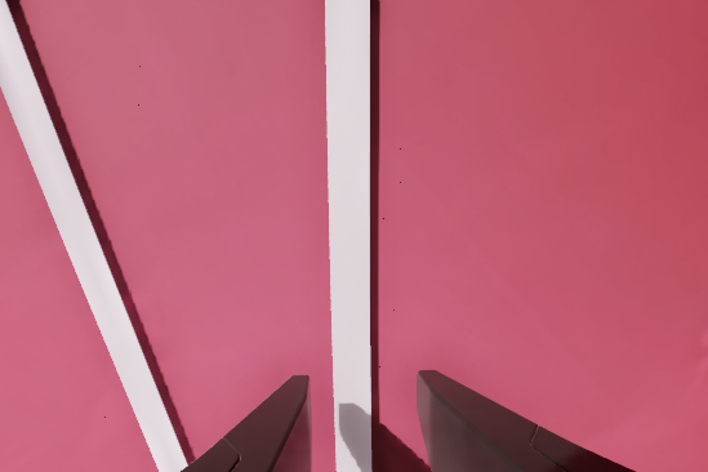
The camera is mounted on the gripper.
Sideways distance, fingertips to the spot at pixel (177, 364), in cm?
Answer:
left: 4.7 cm
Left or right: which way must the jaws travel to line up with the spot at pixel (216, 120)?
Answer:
left
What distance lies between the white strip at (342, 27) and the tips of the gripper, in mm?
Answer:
82 mm
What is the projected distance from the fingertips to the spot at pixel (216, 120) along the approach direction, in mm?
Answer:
12 mm
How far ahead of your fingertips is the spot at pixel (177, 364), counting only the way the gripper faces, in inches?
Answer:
0.4 in
